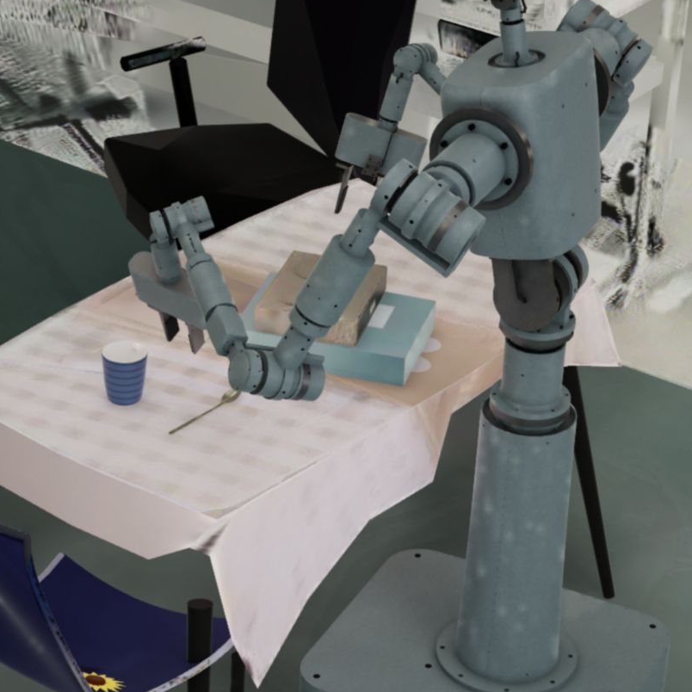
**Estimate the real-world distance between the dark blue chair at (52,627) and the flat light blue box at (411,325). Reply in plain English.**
The straight-line distance between the dark blue chair at (52,627) and the flat light blue box at (411,325) is 0.97 metres.

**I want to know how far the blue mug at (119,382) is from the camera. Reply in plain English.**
The blue mug at (119,382) is at a depth of 4.18 metres.

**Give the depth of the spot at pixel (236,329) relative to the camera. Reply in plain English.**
In camera coordinates, the spot at pixel (236,329) has a depth of 3.76 metres.

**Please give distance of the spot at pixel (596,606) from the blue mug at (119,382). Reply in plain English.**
The straight-line distance between the spot at pixel (596,606) and the blue mug at (119,382) is 0.99 metres.

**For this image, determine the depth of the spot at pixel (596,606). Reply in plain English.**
The spot at pixel (596,606) lies at roughly 4.49 metres from the camera.

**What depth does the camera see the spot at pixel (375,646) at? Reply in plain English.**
Looking through the camera, the spot at pixel (375,646) is about 4.35 metres away.

